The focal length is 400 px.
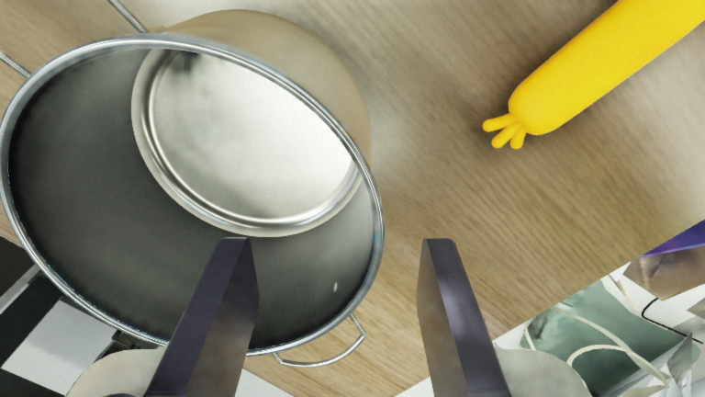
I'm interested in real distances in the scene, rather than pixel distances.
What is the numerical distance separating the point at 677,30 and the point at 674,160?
61mm

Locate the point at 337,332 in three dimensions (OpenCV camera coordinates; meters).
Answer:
(-0.008, 0.072, 0.216)

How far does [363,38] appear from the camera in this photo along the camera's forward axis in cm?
13.8

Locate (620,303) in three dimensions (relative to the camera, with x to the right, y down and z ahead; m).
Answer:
(0.750, 0.295, 1.128)

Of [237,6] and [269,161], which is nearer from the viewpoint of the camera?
[237,6]

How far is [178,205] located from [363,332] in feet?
0.305

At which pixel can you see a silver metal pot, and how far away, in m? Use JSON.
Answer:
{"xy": [255, 157], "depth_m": 0.162}

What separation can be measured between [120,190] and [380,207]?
3.92 inches

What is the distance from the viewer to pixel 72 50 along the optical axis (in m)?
0.079

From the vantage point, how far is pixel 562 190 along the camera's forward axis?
167mm

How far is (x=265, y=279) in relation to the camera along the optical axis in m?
0.152

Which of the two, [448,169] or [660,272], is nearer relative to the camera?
[448,169]

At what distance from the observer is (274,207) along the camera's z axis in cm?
17.4

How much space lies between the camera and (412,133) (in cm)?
15.6

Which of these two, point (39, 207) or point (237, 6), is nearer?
point (39, 207)

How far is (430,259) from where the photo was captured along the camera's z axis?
3.14 inches

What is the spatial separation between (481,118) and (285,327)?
0.337 ft

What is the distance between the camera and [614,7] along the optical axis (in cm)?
12.5
